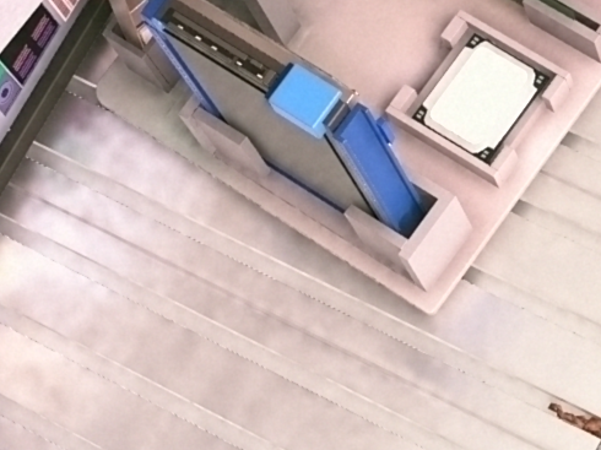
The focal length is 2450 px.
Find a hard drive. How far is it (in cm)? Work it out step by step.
Location: (351, 142)
Edges: (143, 21), (419, 196)
Apparent span = √((419 - 143)² + (196 - 21)²) = 327 px
Actual span ≈ 14.8 cm
Depth = focal length × actual span / apparent span = 2450 × 14.8 / 327 = 110.9 cm
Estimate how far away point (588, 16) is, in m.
1.152
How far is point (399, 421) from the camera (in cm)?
114.8
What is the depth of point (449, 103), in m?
1.166
